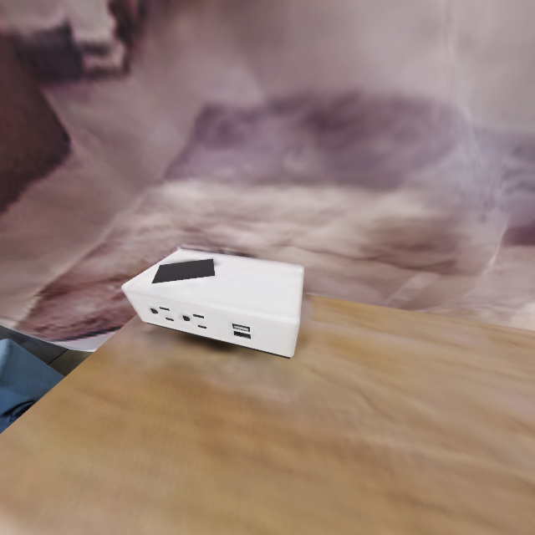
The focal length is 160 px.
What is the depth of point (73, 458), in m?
0.081
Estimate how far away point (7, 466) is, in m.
0.079
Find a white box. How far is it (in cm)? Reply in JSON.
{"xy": [195, 303], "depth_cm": 10.9}
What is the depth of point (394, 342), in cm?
13.4
